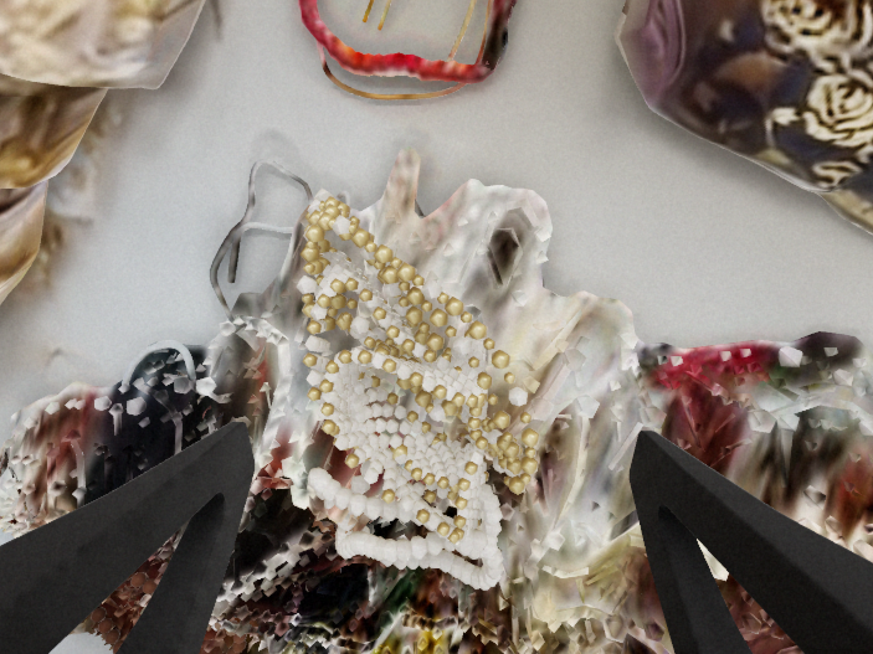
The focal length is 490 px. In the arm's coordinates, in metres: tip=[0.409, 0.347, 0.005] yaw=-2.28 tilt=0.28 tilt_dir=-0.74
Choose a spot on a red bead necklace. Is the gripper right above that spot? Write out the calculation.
Red bead necklace: at (309, 14)
Spot straight below the gripper: (441, 395)
Gap right in the image ~ -0.041 m
Gap up in the image ~ 0.110 m
Image right, in the arm's axes = (cos(yaw), sin(yaw)) = (cos(-2.28), sin(-2.28)) = (-0.651, -0.759)
Image up, in the arm's axes = (-sin(yaw), cos(yaw)) = (0.759, -0.651)
Move = gap right * image right + gap up * image up = -0.041 * (-0.651, -0.759) + 0.110 * (0.759, -0.651) = (0.110, -0.040) m
Target = tip + move = (0.409, 0.347) + (0.110, -0.040) = (0.519, 0.307) m
Distance to move = sqrt(0.110**2 + (-0.040)**2) = 0.117 m
Lined up (within 0.02 m)? 0.117 >= 0.02, so no
